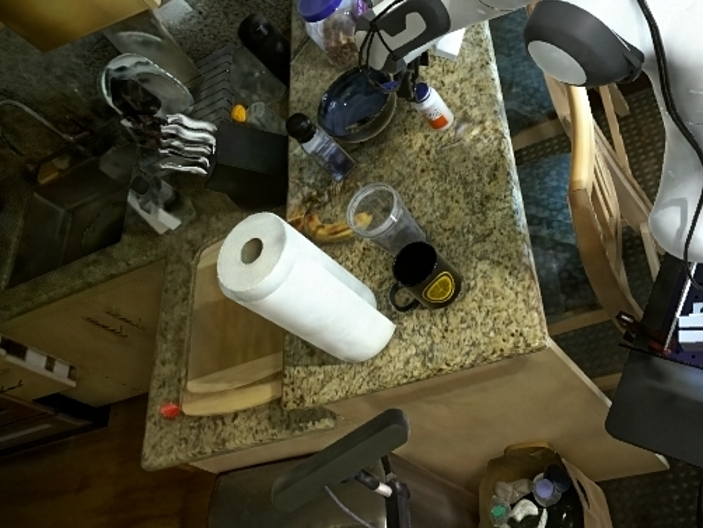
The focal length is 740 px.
The point at (x=493, y=409) has a depth from the camera of 149 centimeters.
The depth of the white paper towel roll at pixel (x=307, y=294) is 115 centimeters.
The range from the camera to the wooden cutting board at pixel (x=209, y=404) is 161 centimeters.
The estimated depth of the black mug at pixel (x=430, y=283) from the camera is 121 centimeters.
The estimated depth of the point at (x=185, y=13) from the camera is 205 centimeters.
From where the picture was taken, the point at (x=189, y=373) is about 166 centimeters away.
Seen from the camera, the point at (x=46, y=198) lies at a depth of 257 centimeters.
The real-world distance between the point at (x=366, y=97) and the white paper towel roll at pixel (x=307, y=294) is approximately 62 centimeters.
